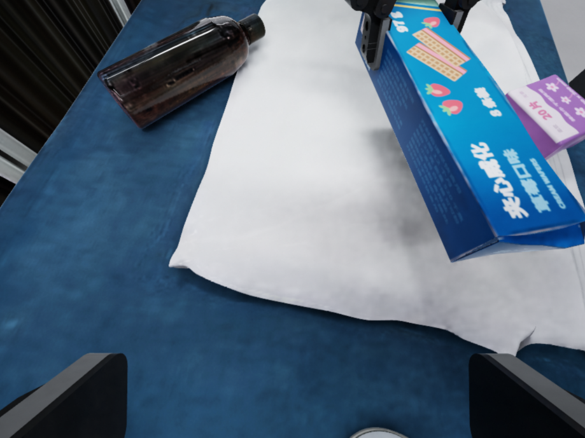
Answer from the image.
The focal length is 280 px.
<question>I'm trying to aim at the blue box at [508, 195] — tell me the sideways and up/down shift. In mm, please.</question>
<answer>110 millimeters to the right; 46 millimeters up</answer>
<question>how far is the dark brown bottle at [165, 75] in front of gripper along the direction its pointing
In mm, please.</question>
<answer>219 millimeters</answer>
<question>I need the distance from the fingertips to pixel [83, 271]. In mm, please.</question>
<answer>272 millimeters</answer>
<question>whats the distance gripper tips -> pixel [208, 421]
In mm, please.</question>
<answer>203 millimeters</answer>
<question>how far should the hand go to the side and up or down to be in front of the dark brown bottle at [165, 75]
In mm, please.</question>
<answer>128 millimeters to the left; 171 millimeters up</answer>
<question>Move the jaws to point at pixel [264, 38]: how far each way, in mm?</question>
<answer>36 millimeters to the left; 265 millimeters up</answer>
